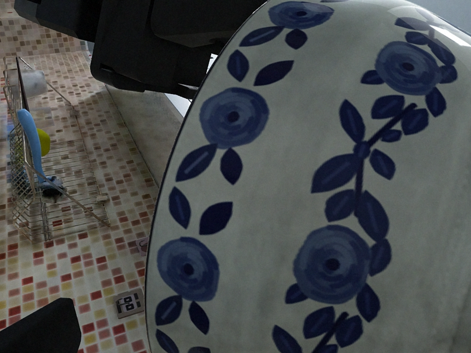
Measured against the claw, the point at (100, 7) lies left.
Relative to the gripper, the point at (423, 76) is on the right.
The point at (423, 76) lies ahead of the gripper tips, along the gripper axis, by 2 centimeters.
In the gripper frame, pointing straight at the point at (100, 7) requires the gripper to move up.
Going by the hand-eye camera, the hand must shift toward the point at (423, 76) up.
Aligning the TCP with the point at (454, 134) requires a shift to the right.
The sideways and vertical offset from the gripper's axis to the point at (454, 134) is 4 centimeters right and 5 centimeters up.
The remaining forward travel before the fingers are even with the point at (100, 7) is 12 centimeters.
